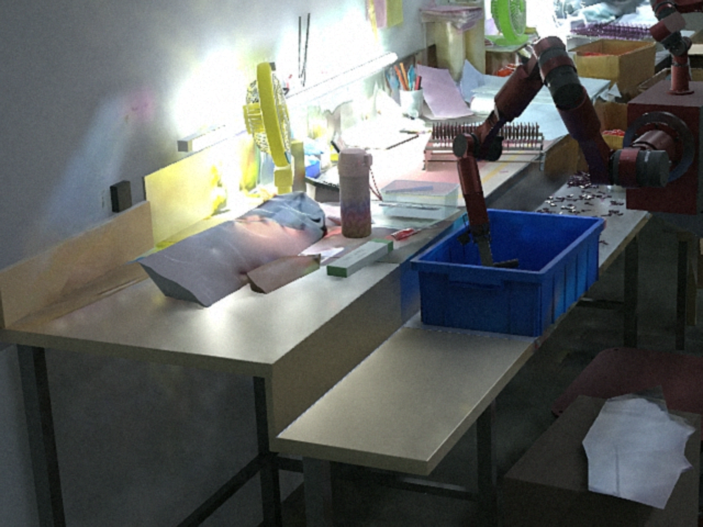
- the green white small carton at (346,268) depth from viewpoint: 3.0 meters
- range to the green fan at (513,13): 4.9 meters
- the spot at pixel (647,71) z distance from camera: 4.9 meters
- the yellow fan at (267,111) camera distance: 3.3 meters
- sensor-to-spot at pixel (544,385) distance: 4.7 meters
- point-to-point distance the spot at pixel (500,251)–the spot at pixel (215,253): 0.8 meters
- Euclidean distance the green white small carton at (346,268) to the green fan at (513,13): 2.2 meters
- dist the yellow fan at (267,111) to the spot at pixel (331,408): 0.9 meters
